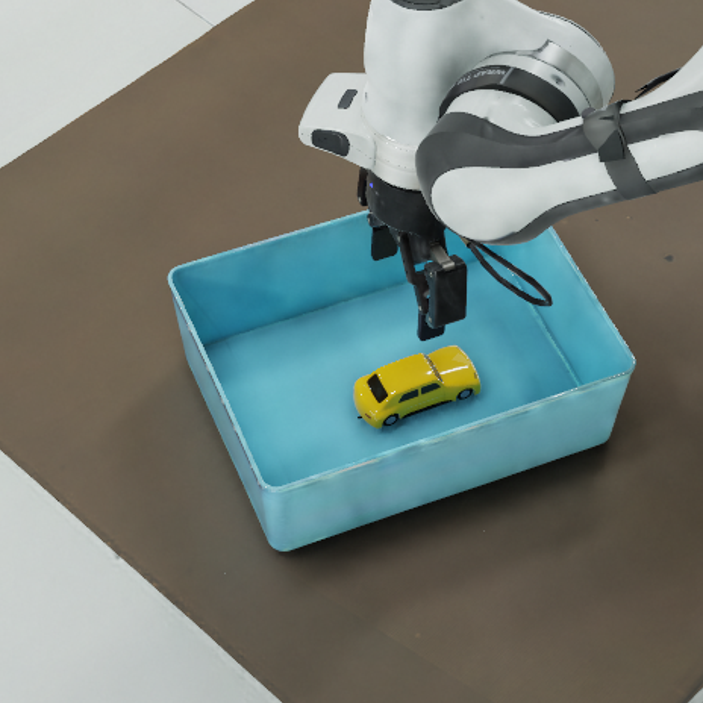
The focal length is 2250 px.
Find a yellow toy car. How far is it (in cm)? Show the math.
Location: (447, 378)
Endpoints: (356, 406), (472, 364)
Size in the image = √((472 − 356)² + (406 − 364)²) = 123 px
True size ≈ 10.5 cm
Distance from the camera = focal length × true size ÷ size in the image = 2250 × 10.5 ÷ 123 = 192.1 cm
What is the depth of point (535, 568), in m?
1.787
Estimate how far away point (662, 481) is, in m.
1.852
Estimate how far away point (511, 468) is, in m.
1.836
